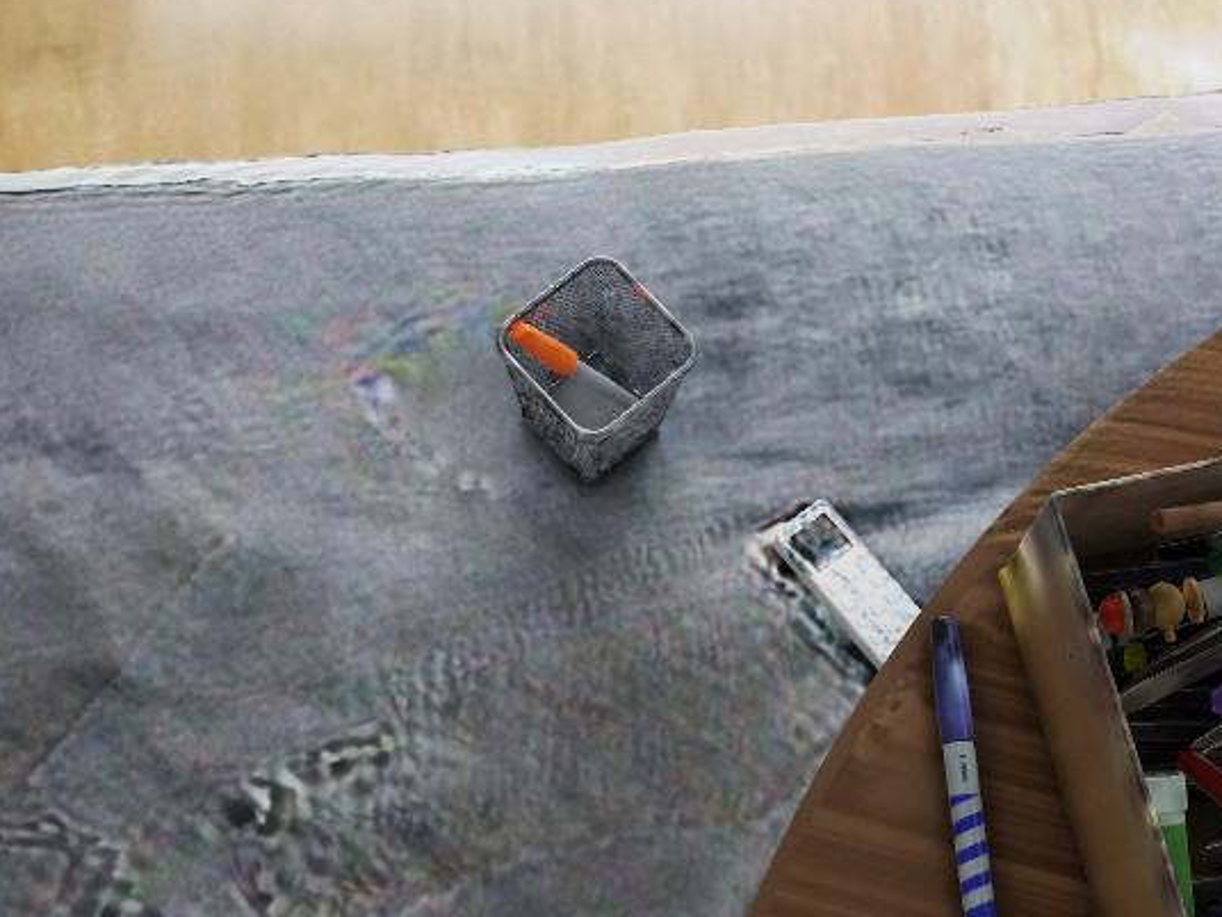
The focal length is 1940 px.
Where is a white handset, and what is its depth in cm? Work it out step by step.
Pixel: (869, 626)
Endpoints: (823, 604), (876, 559)
Span in the image = sqrt((876 - 823)^2 + (604 - 559)^2) = 70 px
True span ≈ 4.6 cm
Depth = focal length * true span / span in the image = 1940 * 4.6 / 70 = 127.5 cm
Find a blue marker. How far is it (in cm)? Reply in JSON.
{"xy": [974, 836], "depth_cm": 72.4}
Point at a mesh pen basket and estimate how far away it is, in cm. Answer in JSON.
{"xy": [575, 414], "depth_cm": 129.6}
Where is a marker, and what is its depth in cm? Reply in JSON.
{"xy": [555, 361], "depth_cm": 121.5}
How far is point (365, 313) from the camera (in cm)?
131.9
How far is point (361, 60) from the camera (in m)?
1.863
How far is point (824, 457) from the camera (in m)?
1.286
